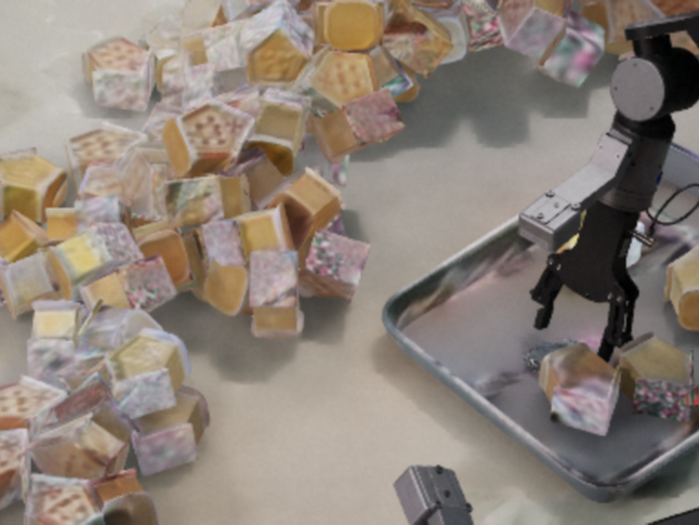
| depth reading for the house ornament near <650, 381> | 3.5 meters |
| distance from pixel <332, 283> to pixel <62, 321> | 0.3 meters |
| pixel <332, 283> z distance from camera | 3.6 meters |
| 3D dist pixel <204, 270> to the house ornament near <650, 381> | 0.4 meters |
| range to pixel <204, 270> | 3.6 meters |
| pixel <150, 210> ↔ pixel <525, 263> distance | 0.4 meters |
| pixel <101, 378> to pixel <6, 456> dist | 0.1 meters |
